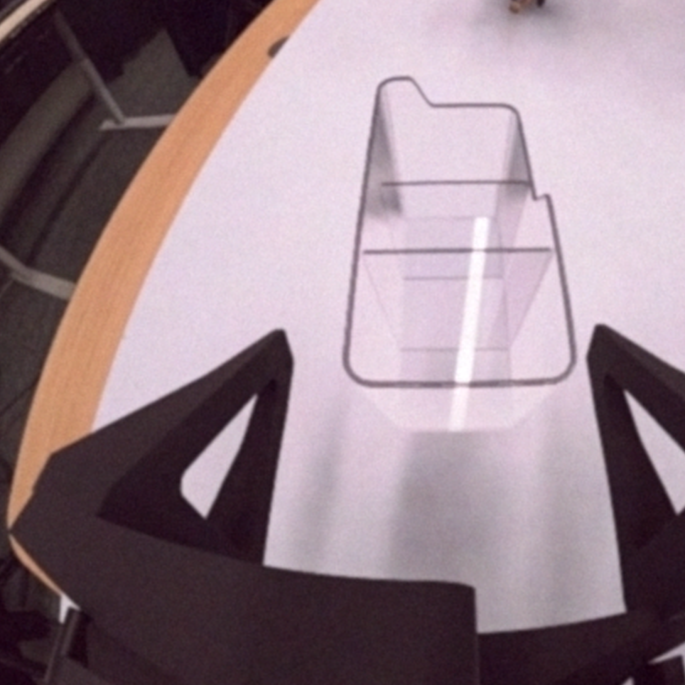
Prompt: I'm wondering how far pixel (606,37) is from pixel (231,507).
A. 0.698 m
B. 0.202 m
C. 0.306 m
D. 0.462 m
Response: D.

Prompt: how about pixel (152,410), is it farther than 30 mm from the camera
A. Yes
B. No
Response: A.

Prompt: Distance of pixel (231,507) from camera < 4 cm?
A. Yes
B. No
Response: B.

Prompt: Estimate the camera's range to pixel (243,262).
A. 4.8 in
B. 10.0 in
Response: B.

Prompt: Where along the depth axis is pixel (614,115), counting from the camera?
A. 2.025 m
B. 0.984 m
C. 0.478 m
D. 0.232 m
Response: D.

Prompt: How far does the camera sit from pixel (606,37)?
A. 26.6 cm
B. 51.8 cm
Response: A.

